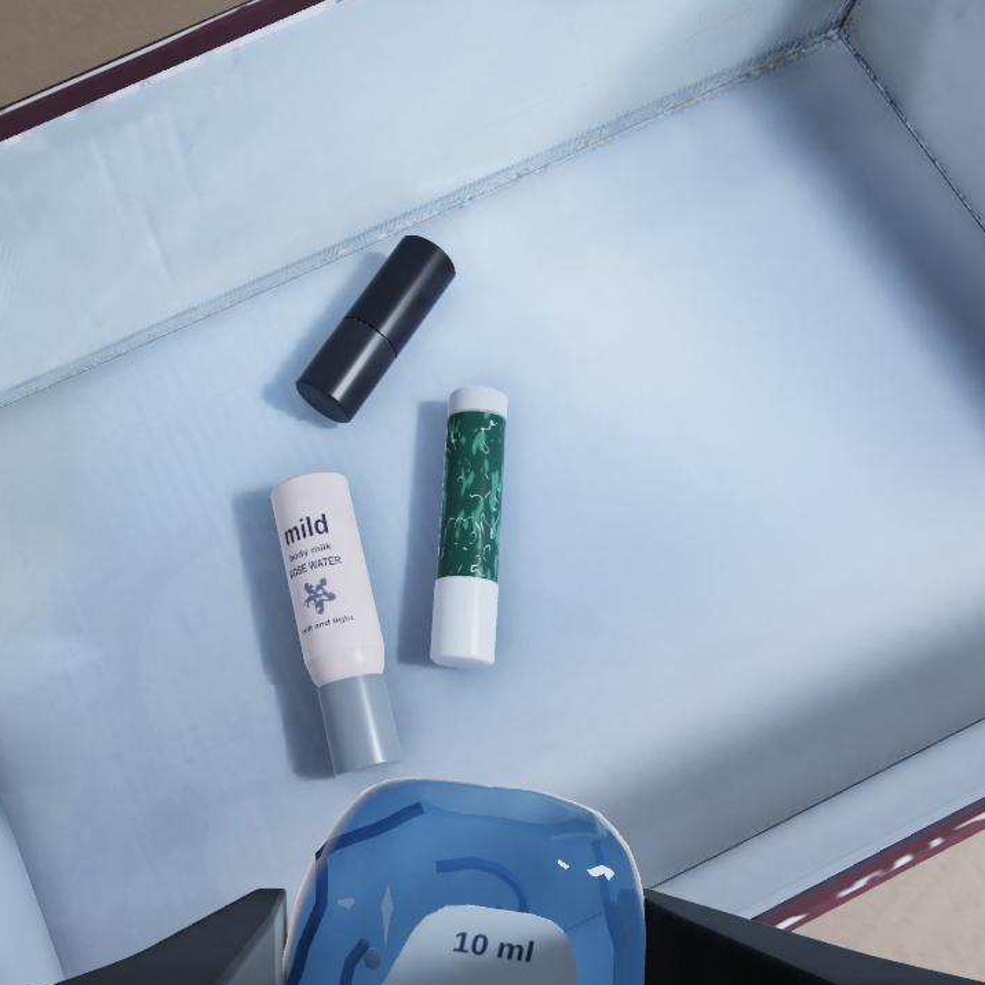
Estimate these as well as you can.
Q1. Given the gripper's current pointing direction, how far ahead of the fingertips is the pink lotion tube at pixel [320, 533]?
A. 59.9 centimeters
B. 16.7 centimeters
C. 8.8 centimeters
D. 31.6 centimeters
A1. B.

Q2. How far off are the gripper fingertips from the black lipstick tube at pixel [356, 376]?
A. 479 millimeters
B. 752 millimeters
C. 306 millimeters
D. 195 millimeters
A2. D.

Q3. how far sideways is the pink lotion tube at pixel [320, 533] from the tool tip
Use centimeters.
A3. 1.5 centimeters to the left

